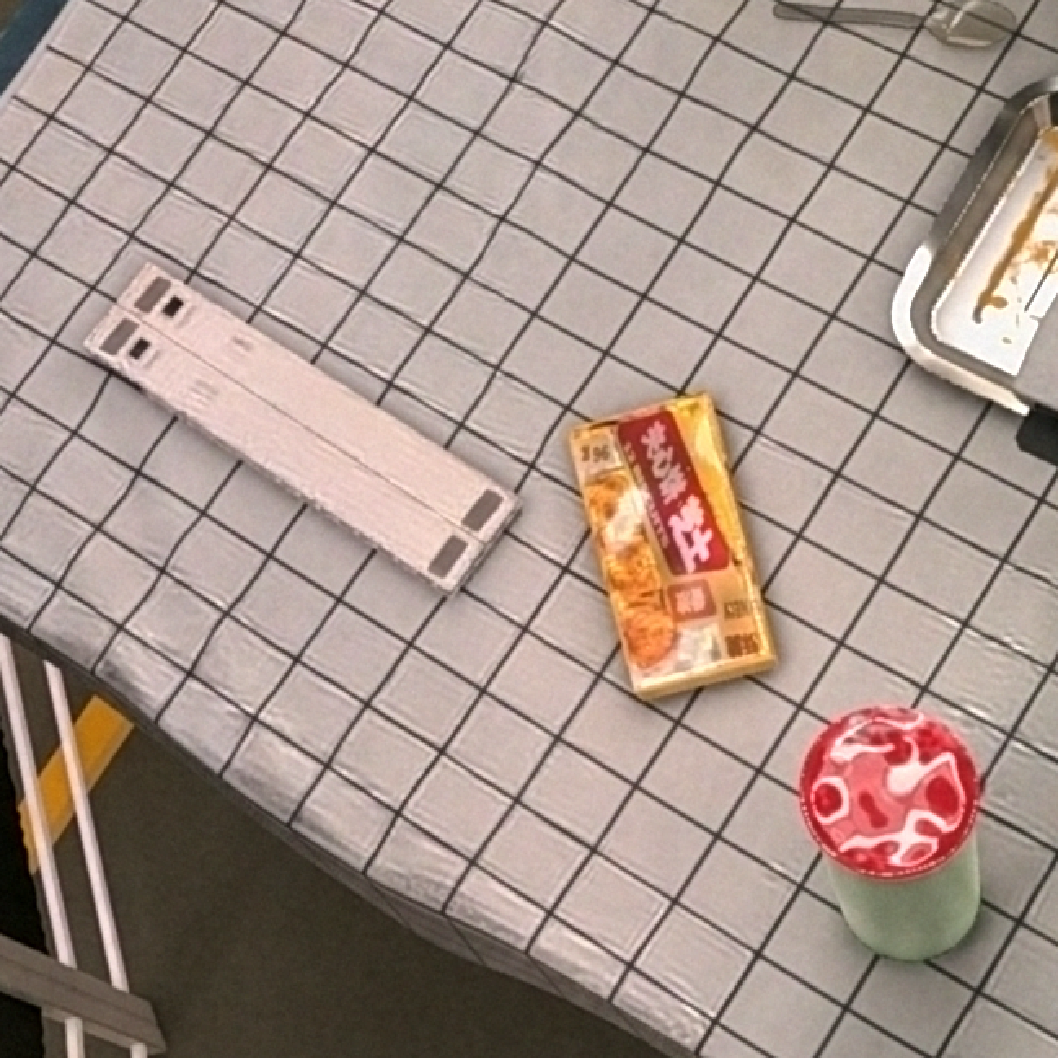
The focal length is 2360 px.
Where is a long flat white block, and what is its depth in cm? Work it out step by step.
Position in the image: (330, 468)
Opposite edges: (267, 476), (332, 378)
Size in pixels = sqrt((332 - 267)^2 + (476 - 378)^2) = 118 px
True size ≈ 6.4 cm
Distance from the camera = focal length * true size / size in pixels = 2360 * 6.4 / 118 = 128.0 cm
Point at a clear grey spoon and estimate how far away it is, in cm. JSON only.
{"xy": [990, 17], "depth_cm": 127.9}
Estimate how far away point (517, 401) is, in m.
1.269
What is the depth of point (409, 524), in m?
1.245
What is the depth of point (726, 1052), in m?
1.120
